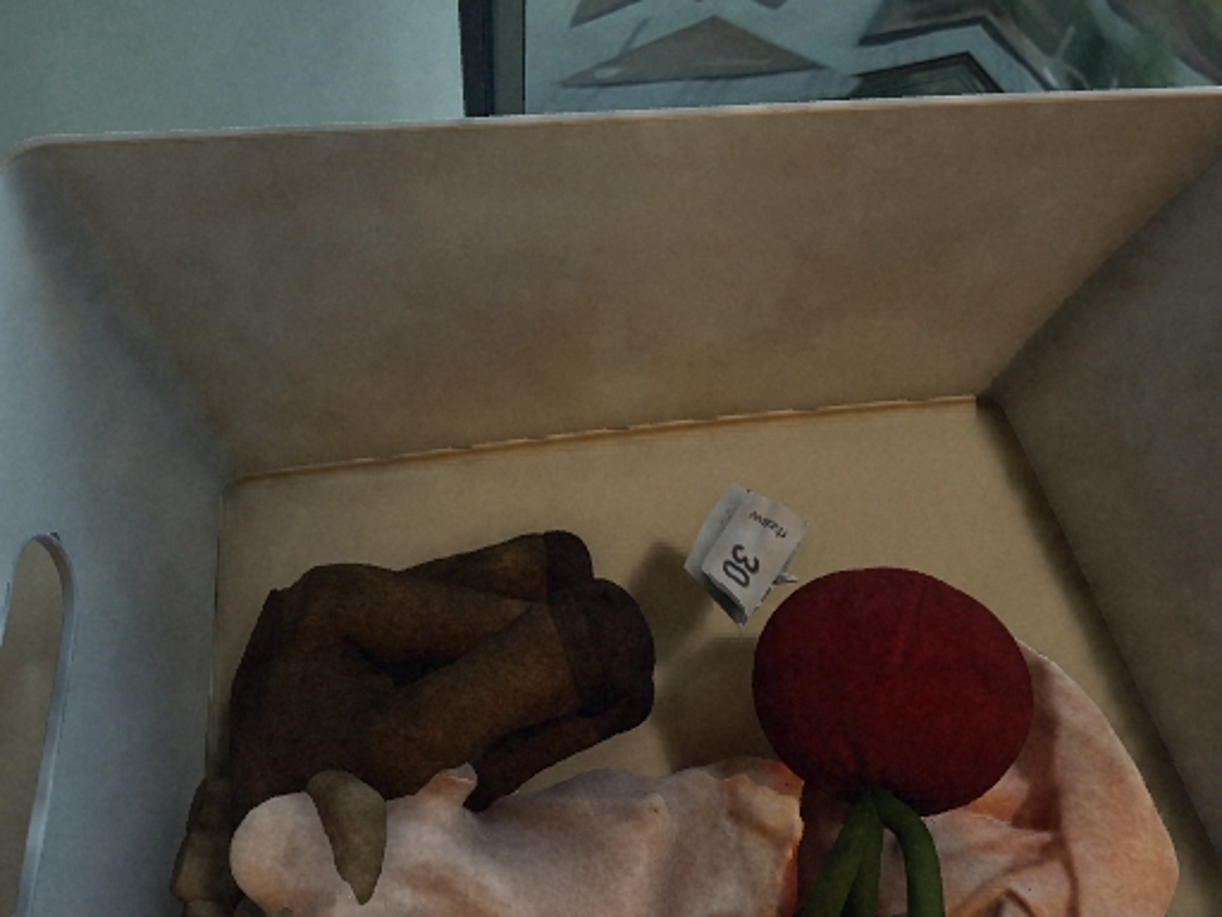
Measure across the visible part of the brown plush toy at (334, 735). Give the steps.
Real span ≈ 14.8 cm
Endpoints: (186, 832), (591, 569)
Apparent span = √((591 - 186)² + (832 - 569)²) = 483 px
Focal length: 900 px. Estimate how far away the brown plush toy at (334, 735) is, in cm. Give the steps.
Depth = focal length · real span / apparent span = 900 · 14.8 / 483 = 27.6 cm
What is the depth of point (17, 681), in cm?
31.5
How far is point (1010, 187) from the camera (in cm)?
30.7
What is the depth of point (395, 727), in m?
0.24
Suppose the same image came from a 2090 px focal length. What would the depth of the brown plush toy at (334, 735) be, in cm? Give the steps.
Depth = focal length · real span / apparent span = 2090 · 14.8 / 483 = 64.0 cm
